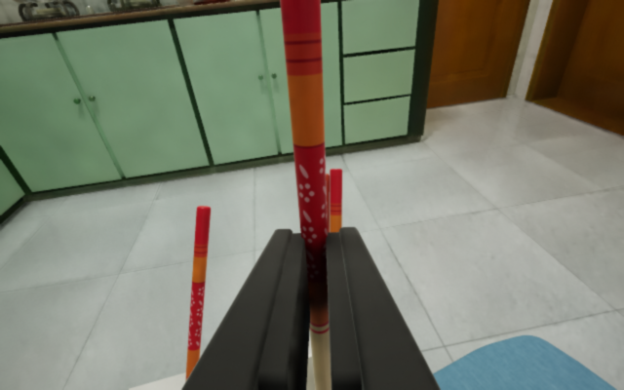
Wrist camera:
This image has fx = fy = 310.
how far ahead along the gripper direction is the red patterned chopstick seen at 199,247
[cm]
around 6.3 cm
Work out how far left or right the red patterned chopstick seen at 199,247 is from the claw. [cm]
left: 5.4 cm
